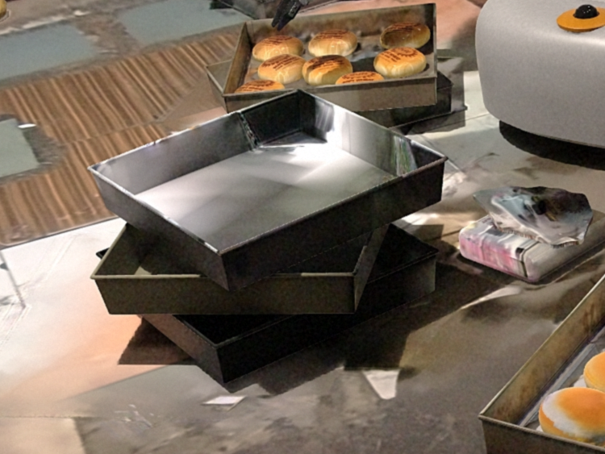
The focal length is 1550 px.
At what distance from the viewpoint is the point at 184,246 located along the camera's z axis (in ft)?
7.324

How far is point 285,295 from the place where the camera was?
7.266ft

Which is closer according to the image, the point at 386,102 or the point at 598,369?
the point at 598,369

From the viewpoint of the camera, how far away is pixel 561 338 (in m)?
2.123

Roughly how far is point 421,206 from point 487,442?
458 millimetres

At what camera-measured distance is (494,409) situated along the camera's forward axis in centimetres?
198.3

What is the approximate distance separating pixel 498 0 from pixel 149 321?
2.896ft

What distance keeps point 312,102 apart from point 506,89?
36.8 centimetres

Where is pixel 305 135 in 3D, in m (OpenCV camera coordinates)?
(0.005, -0.155, 2.611)

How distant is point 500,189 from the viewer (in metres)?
2.518

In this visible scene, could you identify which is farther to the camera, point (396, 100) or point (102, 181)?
point (396, 100)

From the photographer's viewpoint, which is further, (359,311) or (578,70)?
(578,70)

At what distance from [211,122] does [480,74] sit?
0.552 metres

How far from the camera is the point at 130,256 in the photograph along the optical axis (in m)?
2.397

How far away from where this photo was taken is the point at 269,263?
2.179 metres

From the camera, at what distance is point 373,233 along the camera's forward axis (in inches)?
90.64

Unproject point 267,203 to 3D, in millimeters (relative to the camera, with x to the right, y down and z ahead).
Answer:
(-54, -36, 2390)
